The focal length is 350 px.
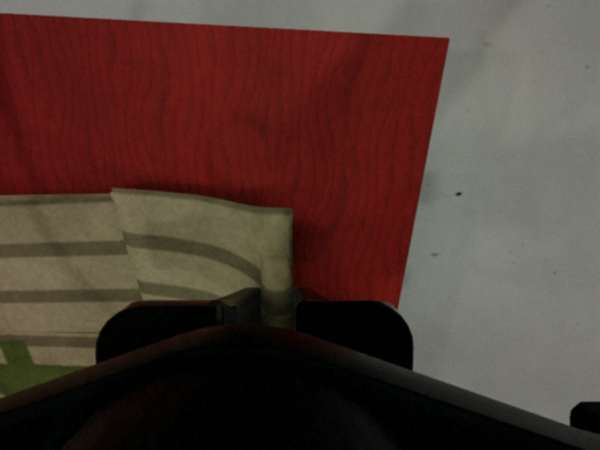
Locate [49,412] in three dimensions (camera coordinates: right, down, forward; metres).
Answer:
(-0.034, 0.026, 0.048)

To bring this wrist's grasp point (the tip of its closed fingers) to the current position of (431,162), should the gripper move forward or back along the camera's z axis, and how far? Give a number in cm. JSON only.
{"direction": "forward", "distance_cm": 10.9}

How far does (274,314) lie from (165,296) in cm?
7.5

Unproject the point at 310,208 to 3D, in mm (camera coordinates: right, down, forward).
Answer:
(5, -8, 161)

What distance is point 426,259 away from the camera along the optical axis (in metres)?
0.28

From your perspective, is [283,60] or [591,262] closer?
[283,60]

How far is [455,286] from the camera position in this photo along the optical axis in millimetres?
286

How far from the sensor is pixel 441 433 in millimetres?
53

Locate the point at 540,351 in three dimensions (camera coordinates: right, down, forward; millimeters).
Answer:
(211, 111, 304)

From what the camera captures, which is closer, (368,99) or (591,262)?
(368,99)

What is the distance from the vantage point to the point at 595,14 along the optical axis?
0.21 m

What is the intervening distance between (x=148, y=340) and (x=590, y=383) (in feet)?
1.31

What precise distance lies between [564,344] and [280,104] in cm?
32.3

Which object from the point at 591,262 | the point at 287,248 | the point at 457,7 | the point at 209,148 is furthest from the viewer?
the point at 591,262

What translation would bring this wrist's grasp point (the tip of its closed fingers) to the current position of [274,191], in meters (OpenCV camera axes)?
(-0.003, -0.052, 0.018)

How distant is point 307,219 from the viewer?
163 mm

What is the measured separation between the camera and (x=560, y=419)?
330 mm

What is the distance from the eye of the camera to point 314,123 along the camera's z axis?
14.7 centimetres

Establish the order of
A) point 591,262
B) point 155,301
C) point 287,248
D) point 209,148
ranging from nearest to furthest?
1. point 155,301
2. point 287,248
3. point 209,148
4. point 591,262

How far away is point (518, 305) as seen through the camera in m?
0.29

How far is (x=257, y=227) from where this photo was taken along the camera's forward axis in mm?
133

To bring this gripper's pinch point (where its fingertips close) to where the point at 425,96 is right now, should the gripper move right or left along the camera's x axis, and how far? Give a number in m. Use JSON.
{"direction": "right", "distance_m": 0.060}

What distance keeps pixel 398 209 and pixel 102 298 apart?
15.3 centimetres

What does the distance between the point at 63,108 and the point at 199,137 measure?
0.199 ft

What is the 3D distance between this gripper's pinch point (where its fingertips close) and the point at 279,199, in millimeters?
52

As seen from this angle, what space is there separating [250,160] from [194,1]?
14.2cm

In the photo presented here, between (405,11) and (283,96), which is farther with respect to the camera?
(405,11)
